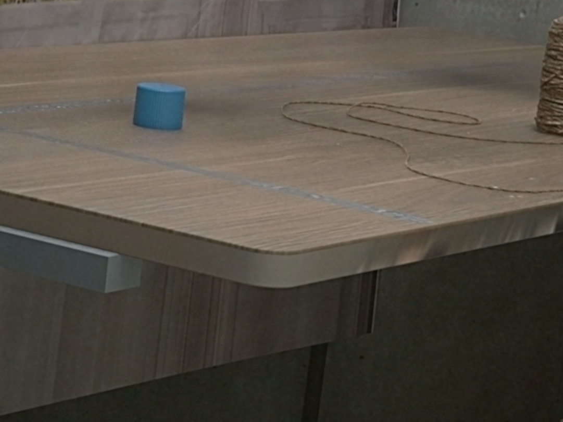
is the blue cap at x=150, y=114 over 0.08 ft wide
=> yes
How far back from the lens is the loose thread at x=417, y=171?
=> About 7.0 ft from the camera.
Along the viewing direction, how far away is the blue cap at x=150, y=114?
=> The camera is 7.2 ft from the blue cap at x=150, y=114.
